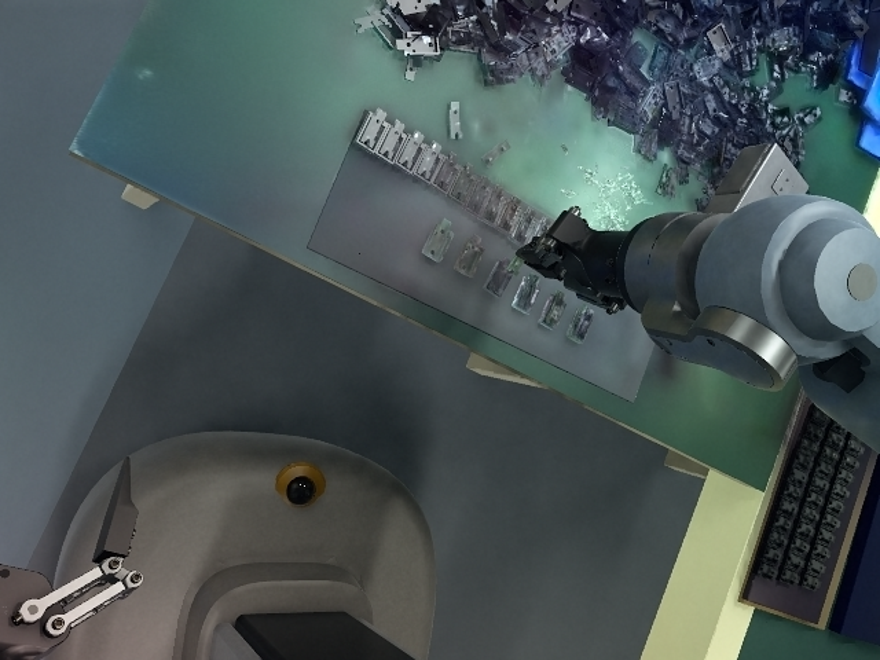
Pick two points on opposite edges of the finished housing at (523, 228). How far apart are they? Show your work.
True size ≈ 3.7 cm
Endpoints: (515, 243), (534, 210)
Apparent size = √((534 − 515)² + (243 − 210)²) = 38 px
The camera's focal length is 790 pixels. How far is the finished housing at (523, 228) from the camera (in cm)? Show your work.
Depth = focal length × true size ÷ apparent size = 790 × 3.7 ÷ 38 = 76.9 cm
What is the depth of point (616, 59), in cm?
78.2
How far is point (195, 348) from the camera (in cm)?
130.2
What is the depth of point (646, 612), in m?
1.785
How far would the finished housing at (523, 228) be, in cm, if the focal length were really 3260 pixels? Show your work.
Depth = focal length × true size ÷ apparent size = 3260 × 3.7 ÷ 38 = 317.4 cm
